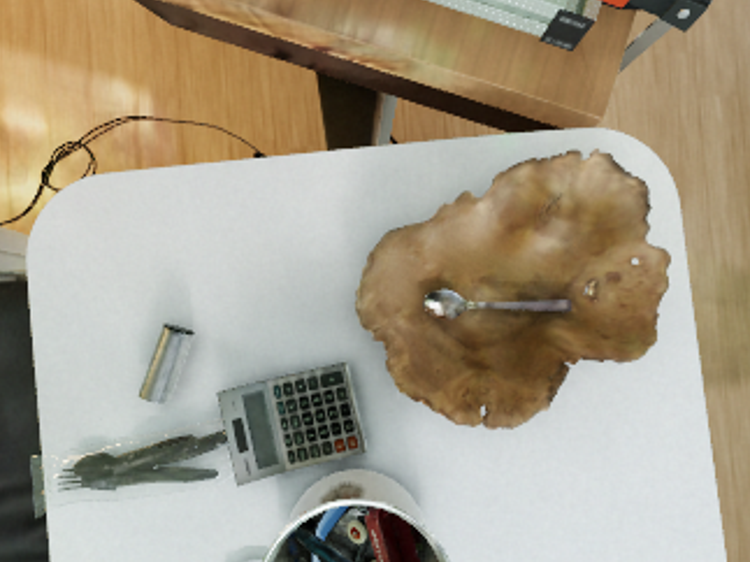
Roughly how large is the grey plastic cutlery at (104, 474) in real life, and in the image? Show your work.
True size: about 23.2 cm
Edges: (32, 489), (229, 449)
Size in pixels = sqrt((229 - 32)^2 + (489 - 449)^2) = 201 px
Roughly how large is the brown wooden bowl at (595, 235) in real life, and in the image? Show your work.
True size: about 29.4 cm
Edges: (385, 364), (650, 225)
Size in pixels = sqrt((650 - 385)^2 + (364 - 225)^2) = 299 px
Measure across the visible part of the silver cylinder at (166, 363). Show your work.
True size: about 8.2 cm
Edges: (153, 401), (179, 327)
Size in pixels = sqrt((179 - 153)^2 + (401 - 327)^2) = 78 px
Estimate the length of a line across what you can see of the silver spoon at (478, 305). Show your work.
True size: about 16.1 cm
Edges: (422, 305), (570, 305)
Size in pixels = 570 - 422 = 148 px
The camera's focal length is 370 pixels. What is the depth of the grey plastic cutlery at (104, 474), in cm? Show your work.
Depth = focal length * true size / size in pixels = 370 * 23.2 / 201 = 42.7 cm
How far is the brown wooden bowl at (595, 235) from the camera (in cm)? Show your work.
Depth = focal length * true size / size in pixels = 370 * 29.4 / 299 = 36.4 cm
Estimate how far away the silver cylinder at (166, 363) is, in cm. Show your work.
Depth = focal length * true size / size in pixels = 370 * 8.2 / 78 = 38.9 cm
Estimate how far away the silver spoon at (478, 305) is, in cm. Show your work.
Depth = focal length * true size / size in pixels = 370 * 16.1 / 148 = 40.3 cm
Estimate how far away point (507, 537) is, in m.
0.41
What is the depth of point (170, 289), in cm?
42.1
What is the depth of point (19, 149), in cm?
116.7
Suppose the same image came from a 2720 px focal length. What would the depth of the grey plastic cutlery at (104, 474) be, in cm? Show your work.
Depth = focal length * true size / size in pixels = 2720 * 23.2 / 201 = 314.0 cm
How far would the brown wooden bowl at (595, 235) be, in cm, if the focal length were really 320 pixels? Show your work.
Depth = focal length * true size / size in pixels = 320 * 29.4 / 299 = 31.5 cm
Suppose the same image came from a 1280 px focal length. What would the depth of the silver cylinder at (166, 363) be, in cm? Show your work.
Depth = focal length * true size / size in pixels = 1280 * 8.2 / 78 = 134.6 cm
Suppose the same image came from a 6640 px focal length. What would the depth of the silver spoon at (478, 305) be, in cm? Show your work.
Depth = focal length * true size / size in pixels = 6640 * 16.1 / 148 = 722.3 cm
